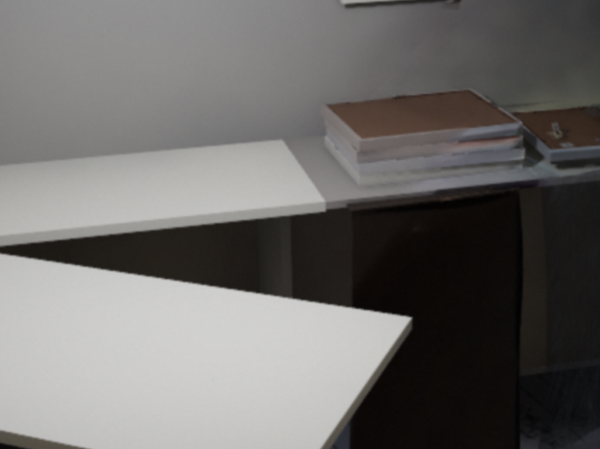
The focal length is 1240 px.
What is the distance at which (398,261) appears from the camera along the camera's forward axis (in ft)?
9.594

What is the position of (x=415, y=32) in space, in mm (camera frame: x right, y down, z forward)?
(306, -509, 3282)

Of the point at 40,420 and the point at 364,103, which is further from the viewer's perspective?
the point at 364,103

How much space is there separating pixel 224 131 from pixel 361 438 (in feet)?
2.889

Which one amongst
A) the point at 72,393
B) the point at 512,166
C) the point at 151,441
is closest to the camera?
the point at 151,441

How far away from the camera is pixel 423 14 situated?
3.269m

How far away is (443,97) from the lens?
3.245m

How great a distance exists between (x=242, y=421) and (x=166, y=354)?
0.900 feet

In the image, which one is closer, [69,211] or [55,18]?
[69,211]

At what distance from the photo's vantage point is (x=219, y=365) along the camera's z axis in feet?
7.093

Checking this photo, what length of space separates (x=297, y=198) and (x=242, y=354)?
0.767m

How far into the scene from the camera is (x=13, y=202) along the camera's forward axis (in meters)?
2.917

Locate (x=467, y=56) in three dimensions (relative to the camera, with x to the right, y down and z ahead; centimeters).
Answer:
(45.2, -45.4, 334.1)

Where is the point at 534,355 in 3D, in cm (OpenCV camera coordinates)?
(71.6, 40.1, 376.9)

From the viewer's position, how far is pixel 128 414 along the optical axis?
6.617 ft

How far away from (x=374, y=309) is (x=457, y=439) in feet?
1.433

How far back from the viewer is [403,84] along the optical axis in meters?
3.330

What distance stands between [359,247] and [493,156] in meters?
0.423

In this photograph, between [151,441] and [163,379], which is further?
[163,379]

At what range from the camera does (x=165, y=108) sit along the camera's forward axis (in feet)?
10.513

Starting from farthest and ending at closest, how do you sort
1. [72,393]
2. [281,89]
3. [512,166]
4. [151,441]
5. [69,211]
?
[281,89]
[512,166]
[69,211]
[72,393]
[151,441]

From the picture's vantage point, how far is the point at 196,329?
7.524ft

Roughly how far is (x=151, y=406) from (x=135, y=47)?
1331mm
